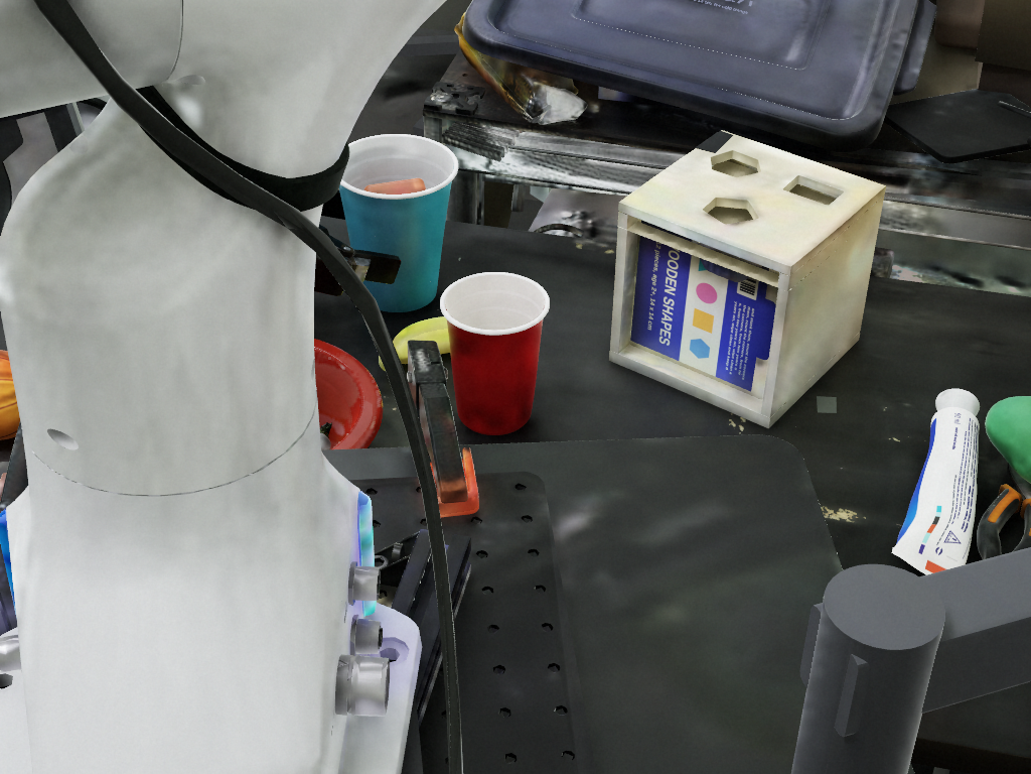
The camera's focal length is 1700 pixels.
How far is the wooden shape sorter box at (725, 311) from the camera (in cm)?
132.4
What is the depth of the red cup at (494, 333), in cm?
119.9
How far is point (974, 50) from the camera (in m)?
1.54
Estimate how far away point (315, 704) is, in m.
0.62
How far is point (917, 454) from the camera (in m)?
1.20
